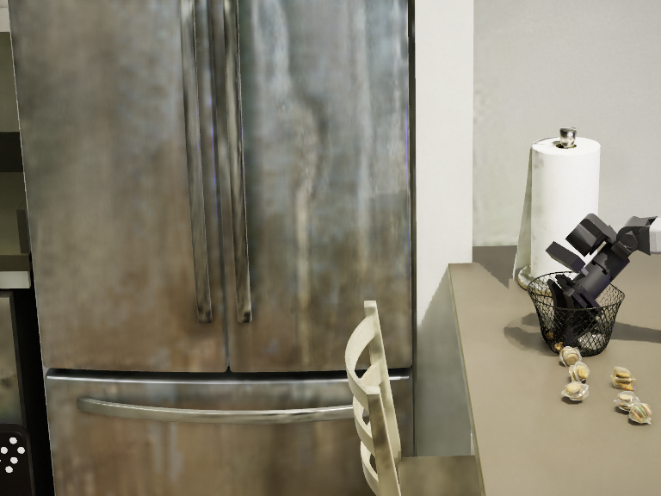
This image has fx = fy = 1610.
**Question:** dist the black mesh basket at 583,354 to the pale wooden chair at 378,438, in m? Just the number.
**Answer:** 0.46

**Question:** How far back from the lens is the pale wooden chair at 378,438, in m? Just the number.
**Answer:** 2.89

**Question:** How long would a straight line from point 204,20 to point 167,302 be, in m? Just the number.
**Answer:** 0.64

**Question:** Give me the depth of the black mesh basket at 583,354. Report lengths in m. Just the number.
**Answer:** 3.08

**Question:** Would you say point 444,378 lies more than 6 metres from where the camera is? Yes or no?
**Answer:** No.

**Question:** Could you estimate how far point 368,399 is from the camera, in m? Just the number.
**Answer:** 2.85

